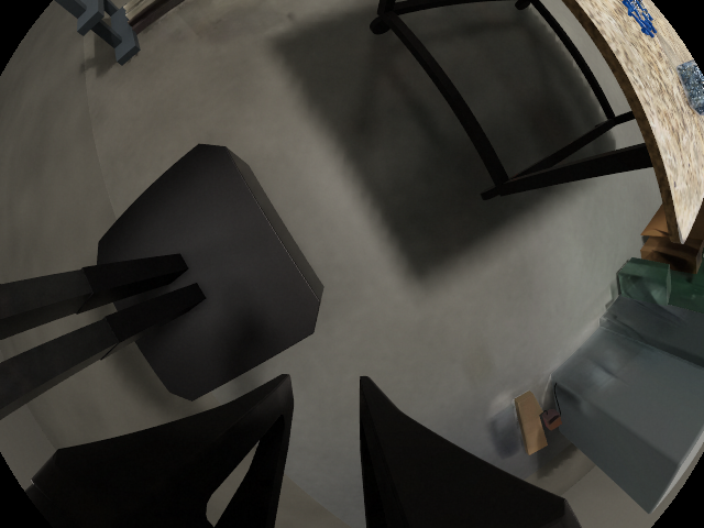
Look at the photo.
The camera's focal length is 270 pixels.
camera range to the spot at x=458, y=487 (centimeters):
2.4
camera depth of the spot at x=233, y=373 (centimeters):
68.9
sensor-to-spot at x=261, y=424 distance (centimeters):
5.5
sensor-to-spot at x=241, y=350 distance (centimeters):
68.4
the spot at x=295, y=274 distance from viewpoint (centimeters):
67.2
real distance the spot at x=184, y=274 to the spot at x=295, y=274 (centimeters):
31.8
